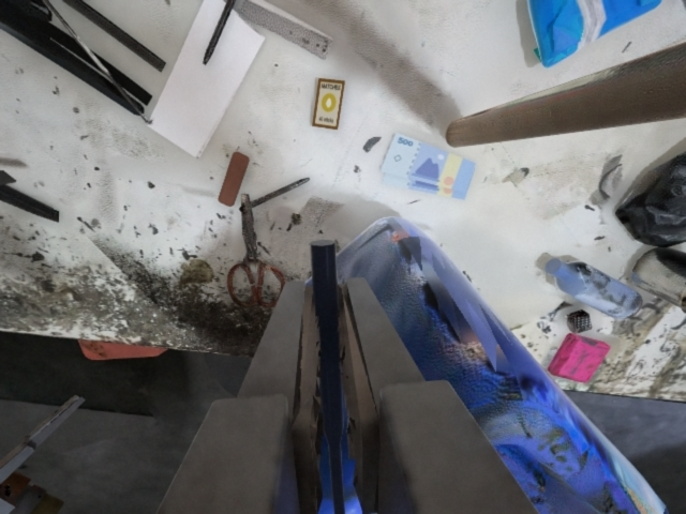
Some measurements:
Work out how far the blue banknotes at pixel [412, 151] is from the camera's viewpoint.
43.7cm
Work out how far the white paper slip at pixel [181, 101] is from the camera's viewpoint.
40.3cm
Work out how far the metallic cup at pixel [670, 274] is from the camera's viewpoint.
46.9cm
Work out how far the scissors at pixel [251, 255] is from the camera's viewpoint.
48.5cm
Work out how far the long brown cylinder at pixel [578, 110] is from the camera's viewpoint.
21.0cm
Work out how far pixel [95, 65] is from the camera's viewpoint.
38.2cm
